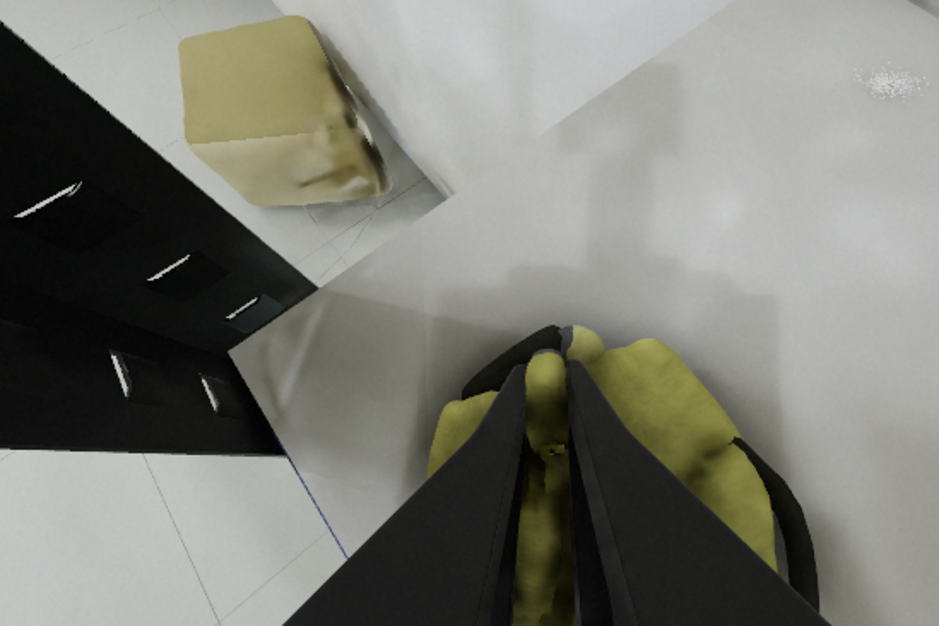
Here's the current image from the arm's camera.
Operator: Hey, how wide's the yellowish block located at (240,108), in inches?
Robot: about 15.3in
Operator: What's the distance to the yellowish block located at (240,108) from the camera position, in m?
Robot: about 1.071m
